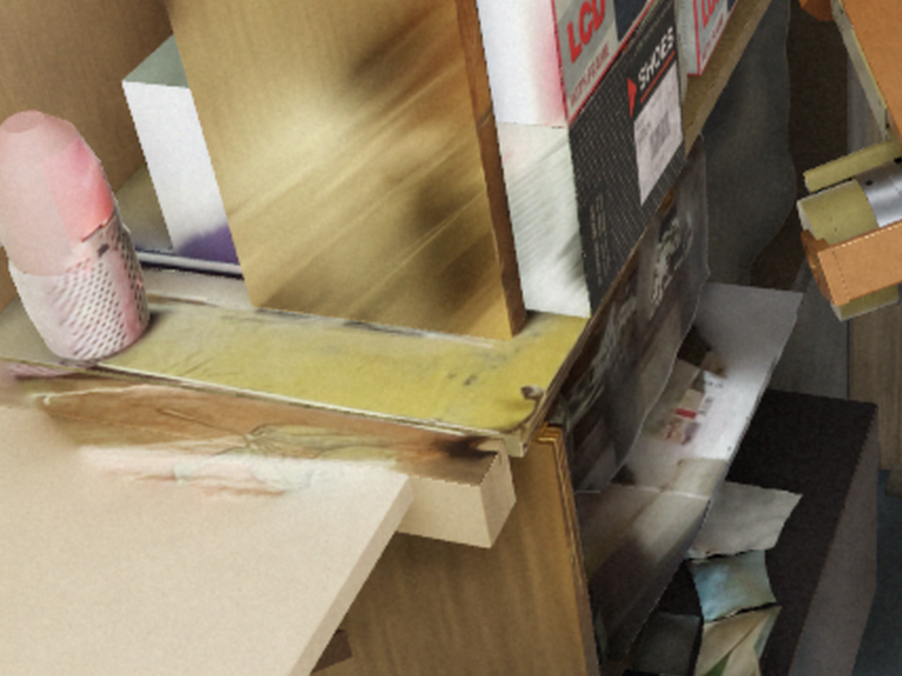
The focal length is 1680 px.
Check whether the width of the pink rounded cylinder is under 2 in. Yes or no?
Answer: No
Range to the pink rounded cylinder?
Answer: The pink rounded cylinder is at a depth of 37.4 in.
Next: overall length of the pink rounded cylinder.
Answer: The maximum extent of the pink rounded cylinder is roughly 6.0 in.
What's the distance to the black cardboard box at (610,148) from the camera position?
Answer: The black cardboard box at (610,148) is at a depth of 38.0 in.
